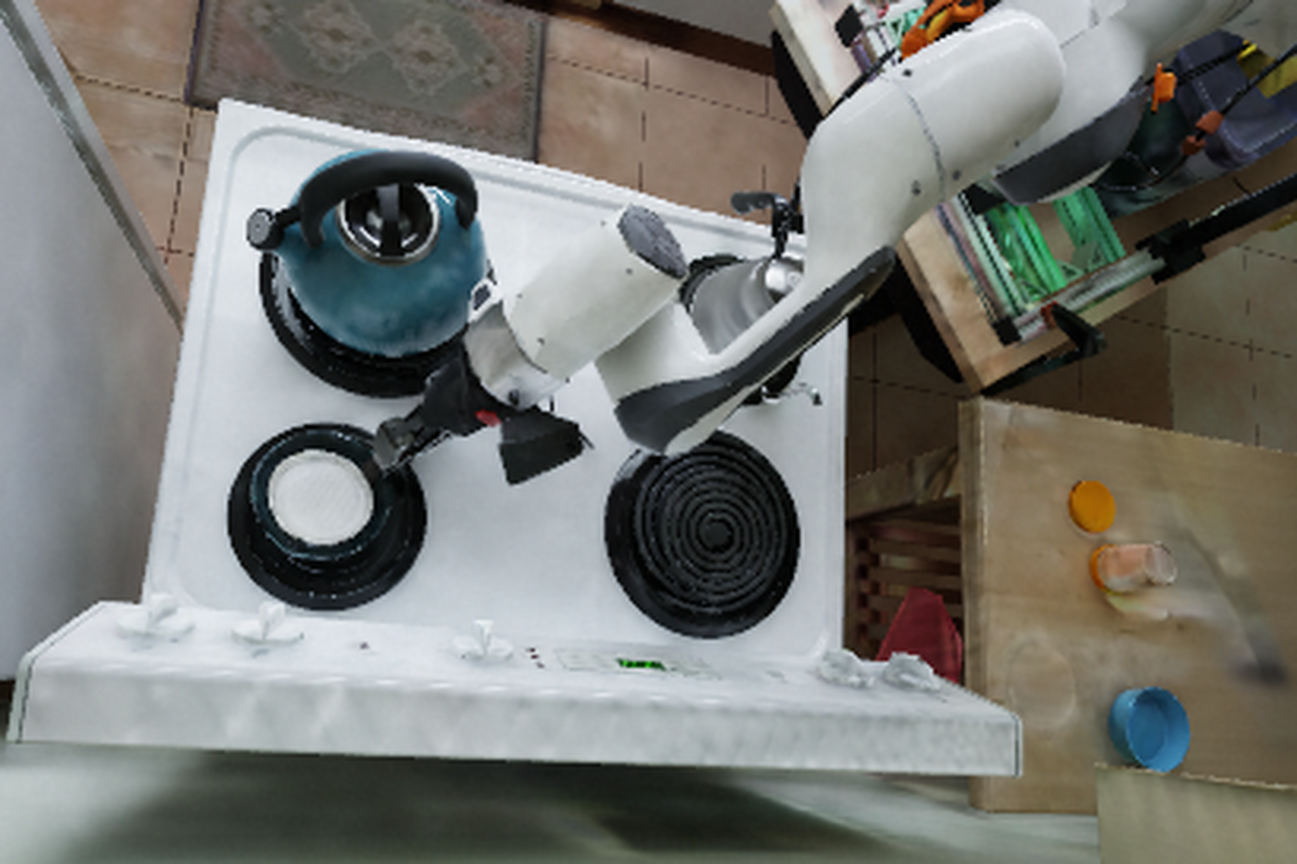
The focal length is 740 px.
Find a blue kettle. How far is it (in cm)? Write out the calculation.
Location: (349, 299)
Edge pixels: (322, 164), (458, 330)
Size in the image = √((458 − 322)² + (330 − 164)²) = 215 px
Physical size ≈ 18.5 cm
Depth = focal length × physical size ÷ size in the image = 740 × 18.5 ÷ 215 = 63.7 cm
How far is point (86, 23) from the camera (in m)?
1.595
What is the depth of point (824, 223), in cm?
58.1
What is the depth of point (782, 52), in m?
1.055
